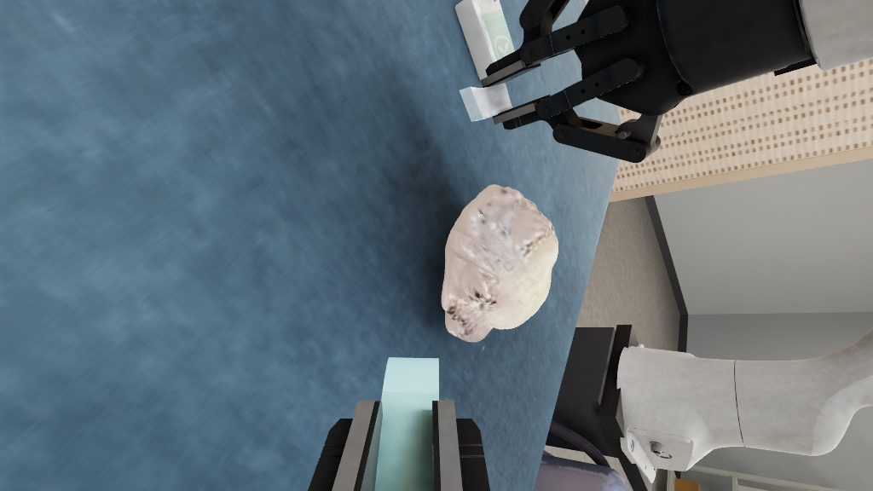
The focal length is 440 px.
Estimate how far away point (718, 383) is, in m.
0.57
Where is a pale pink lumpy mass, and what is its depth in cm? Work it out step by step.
Pixel: (501, 259)
Edge pixels: (479, 340), (516, 190)
Size in the image = √((516 − 479)² + (340 − 190)²) = 154 px
Real size ≈ 11.7 cm
Distance from the camera = focal length × real size ÷ size in the image = 440 × 11.7 ÷ 154 = 33.4 cm
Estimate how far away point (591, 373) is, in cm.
65.0
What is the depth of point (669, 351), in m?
0.67
